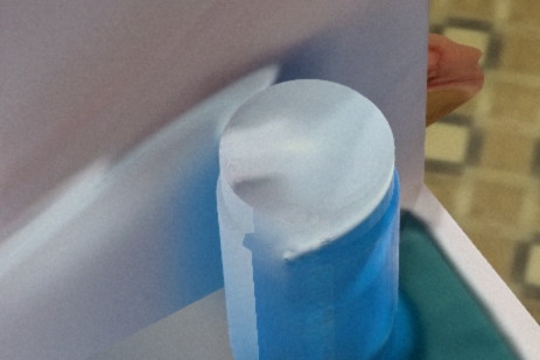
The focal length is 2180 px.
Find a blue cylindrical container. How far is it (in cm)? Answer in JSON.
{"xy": [336, 303], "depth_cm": 107.2}
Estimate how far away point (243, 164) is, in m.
1.03
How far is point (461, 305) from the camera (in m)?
1.19
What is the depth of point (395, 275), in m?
1.11
